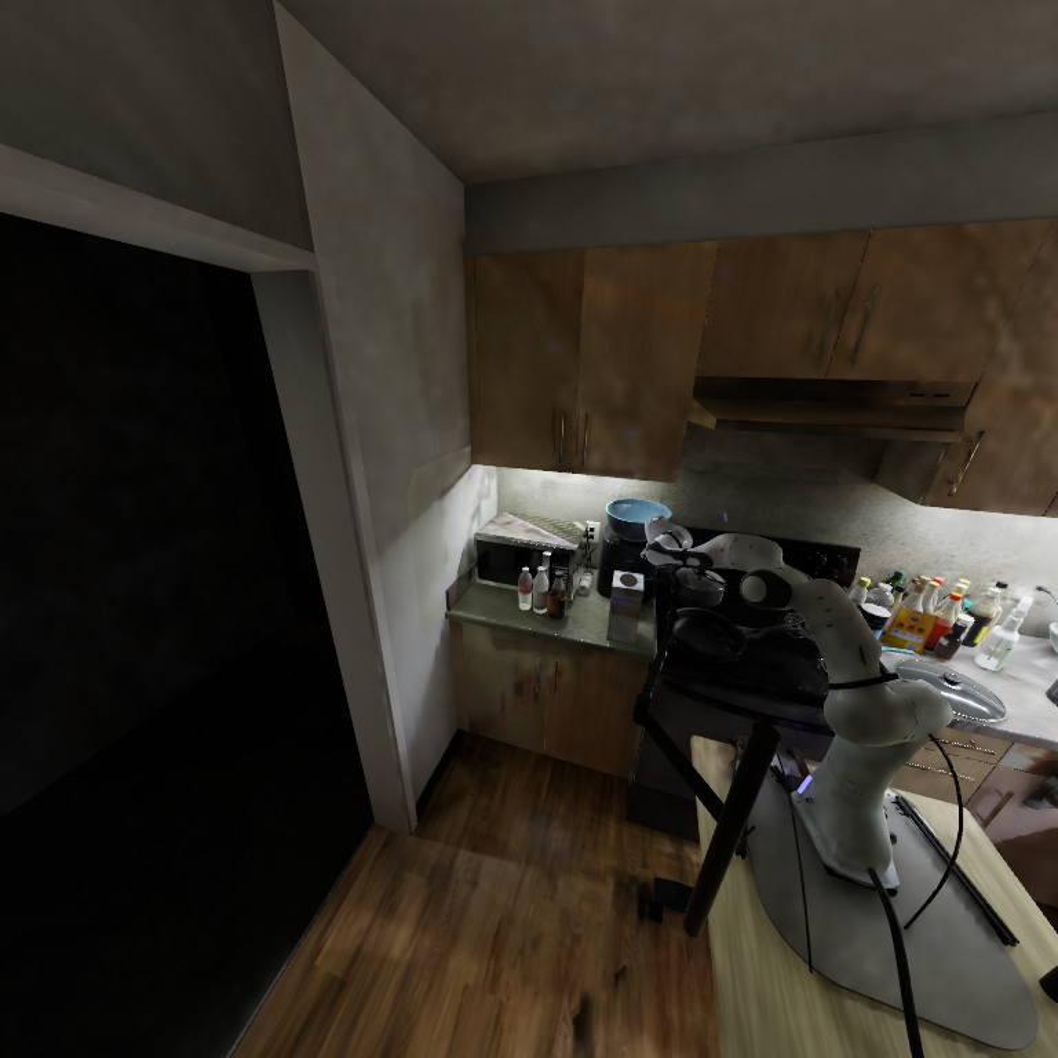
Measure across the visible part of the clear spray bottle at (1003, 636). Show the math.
Actual size ~ 28.4 cm
Edges: (983, 667), (1029, 598)
Size in pixels = sqrt((1029 - 983)**2 + (667 - 598)**2) = 83 px
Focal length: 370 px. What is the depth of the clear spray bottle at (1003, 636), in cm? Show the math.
Depth = focal length * actual size / size in pixels = 370 * 28.4 / 83 = 126.6 cm
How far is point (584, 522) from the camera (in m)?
1.91
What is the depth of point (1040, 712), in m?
1.18
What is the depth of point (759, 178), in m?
1.06
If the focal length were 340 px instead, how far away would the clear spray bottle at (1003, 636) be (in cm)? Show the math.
Depth = focal length * actual size / size in pixels = 340 * 28.4 / 83 = 116.3 cm
